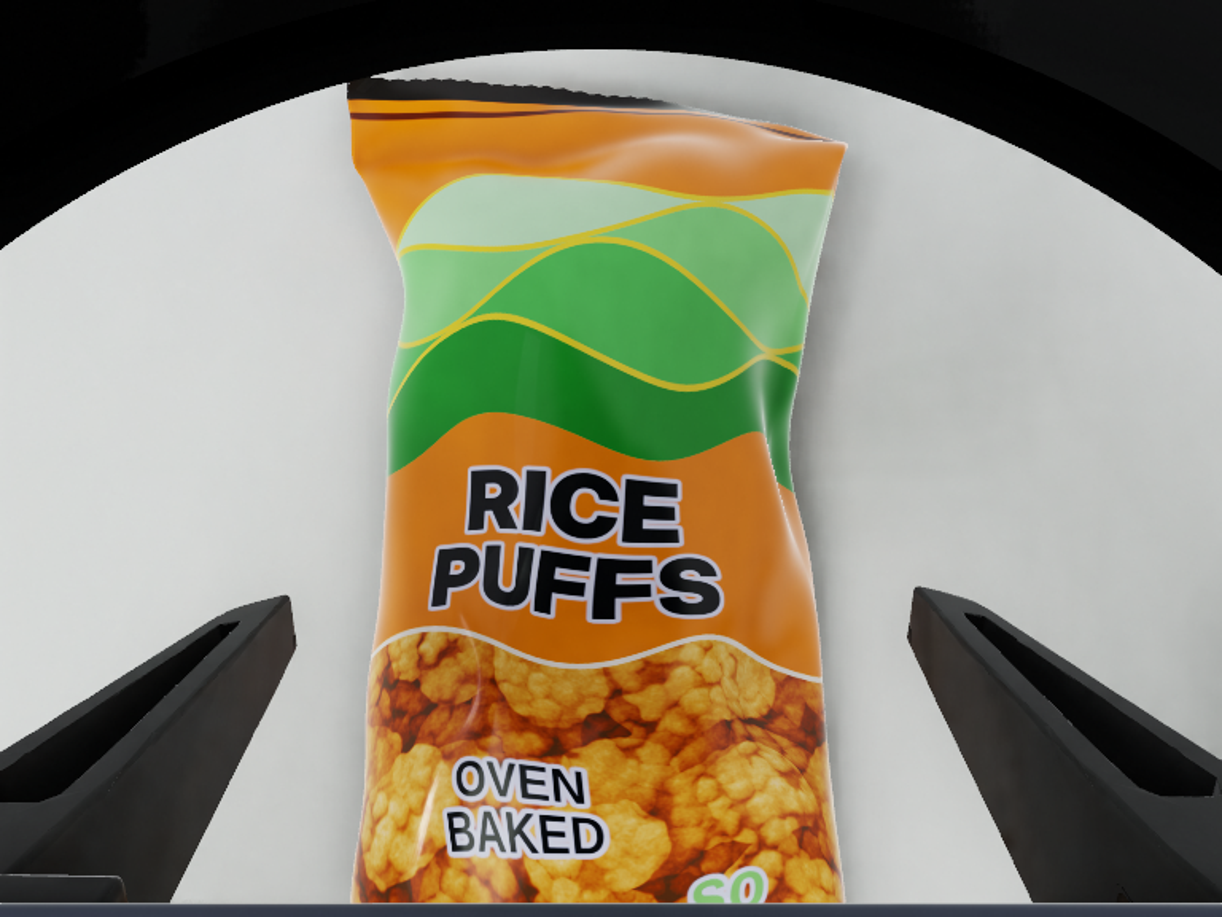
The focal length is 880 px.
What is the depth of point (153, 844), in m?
0.091
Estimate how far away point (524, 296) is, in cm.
15.4
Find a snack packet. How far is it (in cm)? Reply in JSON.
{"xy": [649, 510], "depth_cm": 14.7}
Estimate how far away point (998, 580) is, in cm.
18.9
